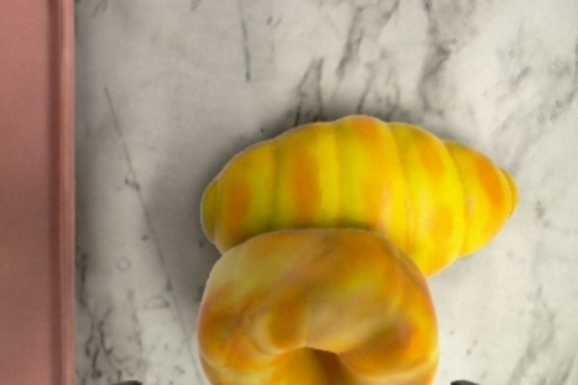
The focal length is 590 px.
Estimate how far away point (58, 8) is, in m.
0.222
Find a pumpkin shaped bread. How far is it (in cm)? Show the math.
Location: (358, 340)
Opposite edges: (197, 335), (437, 335)
Size in the image = 437 - 197 = 240 px
True size ≈ 8.3 cm
Depth = focal length · true size / size in the image = 590 · 8.3 / 240 = 20.4 cm
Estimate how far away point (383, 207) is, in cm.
21.7
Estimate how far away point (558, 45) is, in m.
0.252
